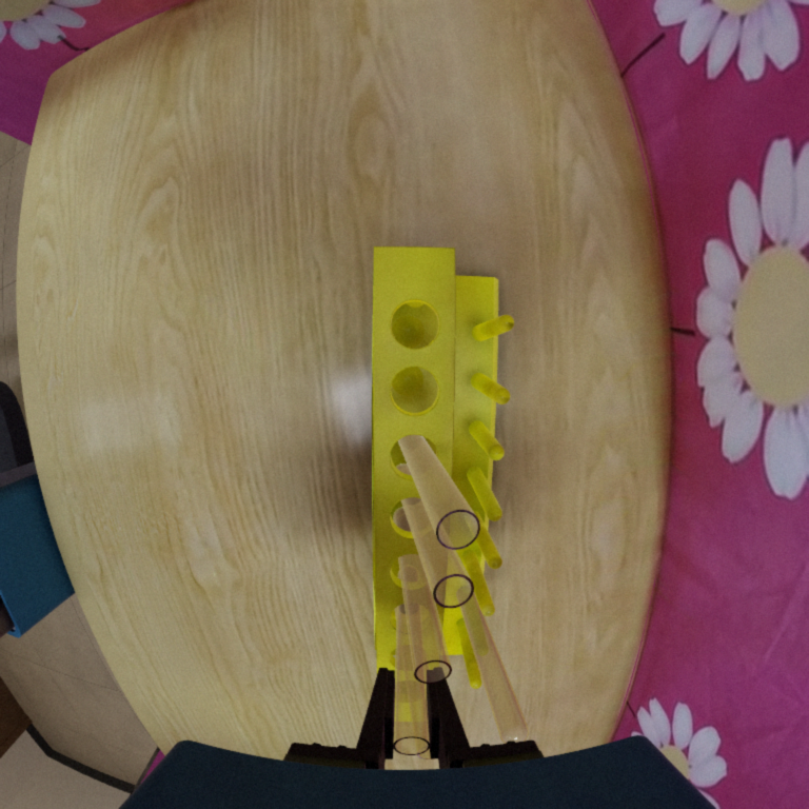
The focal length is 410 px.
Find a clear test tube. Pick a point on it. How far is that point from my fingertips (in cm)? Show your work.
Where the fingertips would meet: pixel (410, 688), depth ~ 15.5 cm
Clear test tube: pixel (437, 492), depth ~ 14.0 cm
Ahead = object depth - fingertip depth = 14.0 - 15.5 = -1.5 cm
Right of the fingertips ~ 0.9 cm
Down from the fingertips ~ -10.0 cm
Distance = sqrt(ahead**2 + right**2 + down**2) = sqrt((-1.5)**2 + 0.9**2 + (-10.0)**2) = 10.2 cm
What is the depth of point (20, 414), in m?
0.595
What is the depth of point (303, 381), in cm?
27.7
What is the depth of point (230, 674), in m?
0.315
